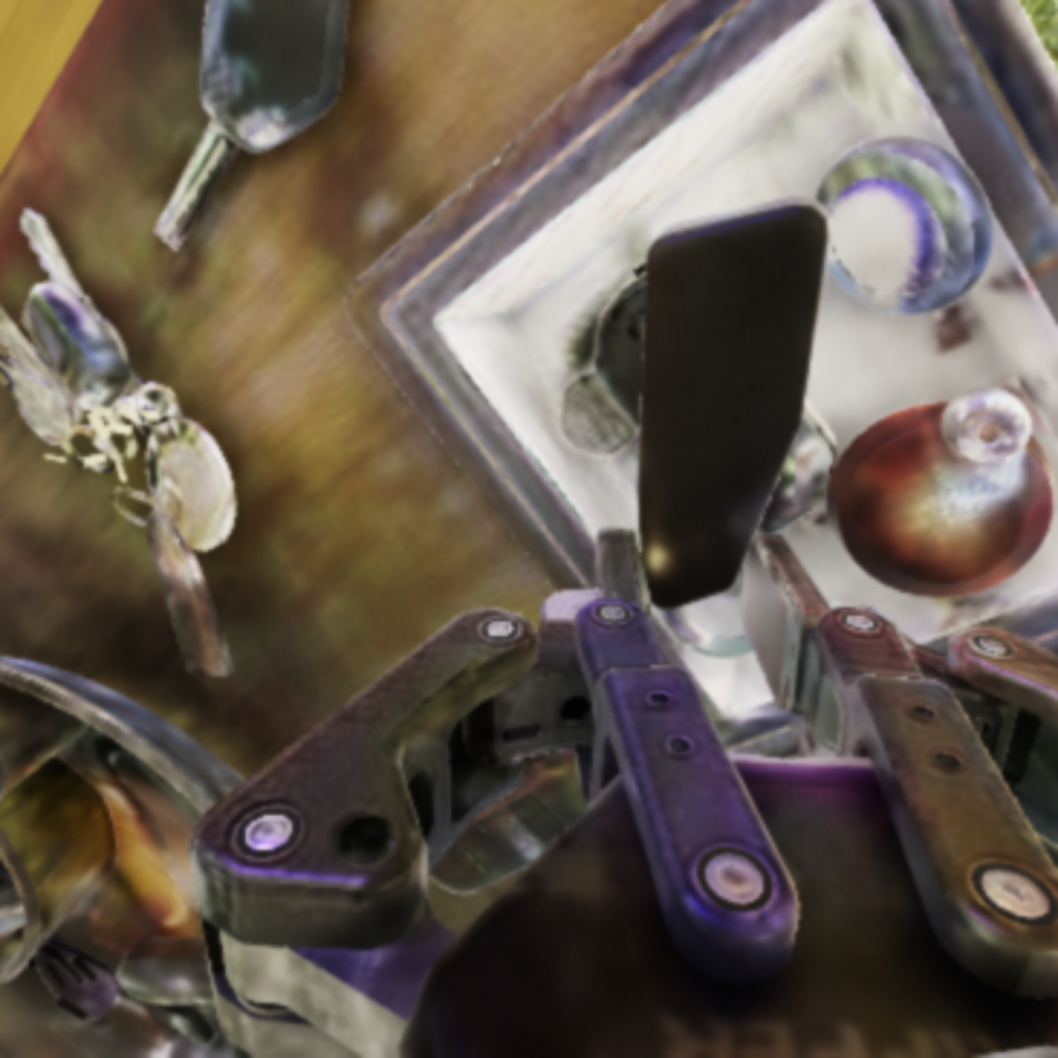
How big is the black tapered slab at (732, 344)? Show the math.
Physical size ≈ 7.6 cm
Edges: (722, 592), (739, 208)
Apparent size = √((739 − 722)² + (592 − 208)²) = 384 px
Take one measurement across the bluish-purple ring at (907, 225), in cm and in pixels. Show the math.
Physical size ≈ 3.5 cm
Edges: (892, 136), (922, 314)
Apparent size = √((922 − 892)² + (314 − 136)²) = 181 px
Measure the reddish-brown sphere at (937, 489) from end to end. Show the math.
Physical size ≈ 4.3 cm
Edges: (910, 406), (972, 592)
Apparent size = √((972 − 910)² + (592 − 406)²) = 196 px
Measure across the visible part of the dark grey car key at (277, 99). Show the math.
Physical size ≈ 3.3 cm
Edges: (200, 81), (326, 111)
Apparent size = √((326 − 200)² + (111 − 81)²) = 130 px
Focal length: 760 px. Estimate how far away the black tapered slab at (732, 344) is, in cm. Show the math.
Distance = focal length × physical size ÷ apparent size = 760 × 7.6 ÷ 384 = 15.0 cm
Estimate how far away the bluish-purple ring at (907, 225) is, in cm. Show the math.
Distance = focal length × physical size ÷ apparent size = 760 × 3.5 ÷ 181 = 14.7 cm
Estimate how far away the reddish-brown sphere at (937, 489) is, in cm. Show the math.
Distance = focal length × physical size ÷ apparent size = 760 × 4.3 ÷ 196 = 16.7 cm
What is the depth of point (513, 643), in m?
0.115
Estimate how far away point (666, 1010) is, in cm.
6.4
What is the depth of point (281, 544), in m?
0.252
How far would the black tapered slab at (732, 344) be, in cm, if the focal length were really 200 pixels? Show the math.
Distance = focal length × physical size ÷ apparent size = 200 × 7.6 ÷ 384 = 4.0 cm
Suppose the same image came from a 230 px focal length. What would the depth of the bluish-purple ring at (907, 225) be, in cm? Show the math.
Distance = focal length × physical size ÷ apparent size = 230 × 3.5 ÷ 181 = 4.4 cm
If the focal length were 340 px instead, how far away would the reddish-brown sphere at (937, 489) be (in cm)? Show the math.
Distance = focal length × physical size ÷ apparent size = 340 × 4.3 ÷ 196 = 7.5 cm
